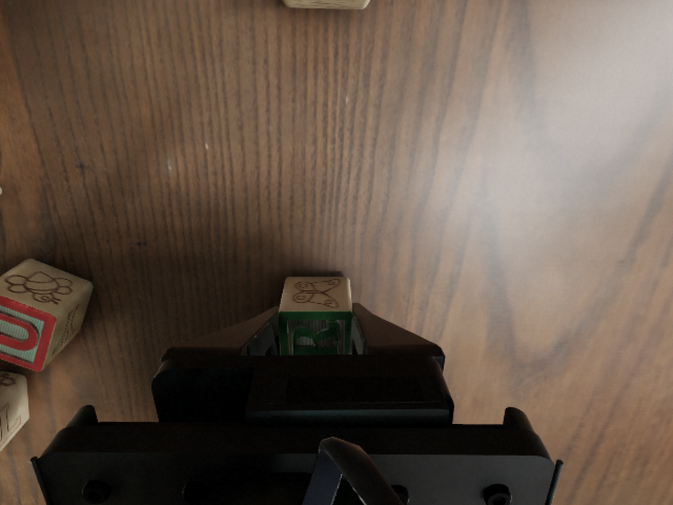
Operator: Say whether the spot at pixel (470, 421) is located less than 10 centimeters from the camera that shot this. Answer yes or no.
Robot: no
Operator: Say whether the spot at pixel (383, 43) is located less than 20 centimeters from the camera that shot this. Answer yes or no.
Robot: yes
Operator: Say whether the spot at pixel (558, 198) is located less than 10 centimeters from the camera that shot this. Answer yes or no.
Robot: no
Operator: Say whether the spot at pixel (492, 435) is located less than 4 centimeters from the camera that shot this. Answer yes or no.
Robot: no
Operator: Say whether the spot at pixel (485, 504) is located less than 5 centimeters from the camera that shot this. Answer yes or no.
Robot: no
